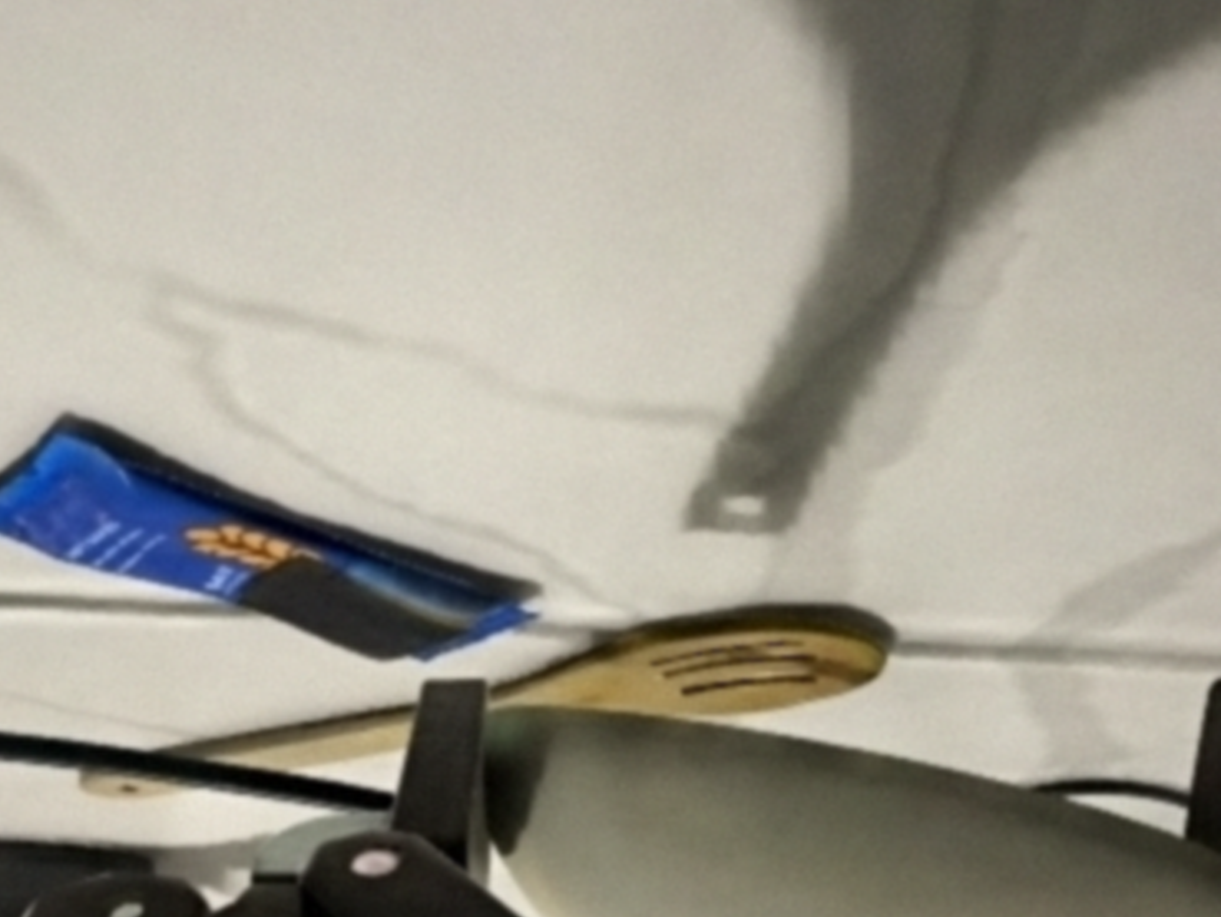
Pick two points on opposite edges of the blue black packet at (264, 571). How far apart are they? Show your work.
Actual size ≈ 11.4 cm
Edges: (17, 479), (463, 645)
Apparent size = √((463 − 17)² + (645 − 479)²) = 476 px
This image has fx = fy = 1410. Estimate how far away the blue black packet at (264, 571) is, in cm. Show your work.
Distance = focal length × actual size / apparent size = 1410 × 11.4 / 476 = 33.8 cm
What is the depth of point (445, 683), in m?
0.152
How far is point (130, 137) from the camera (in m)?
0.211
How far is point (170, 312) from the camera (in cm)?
25.2
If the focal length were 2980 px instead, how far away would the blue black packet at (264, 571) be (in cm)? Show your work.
Distance = focal length × actual size / apparent size = 2980 × 11.4 / 476 = 71.4 cm
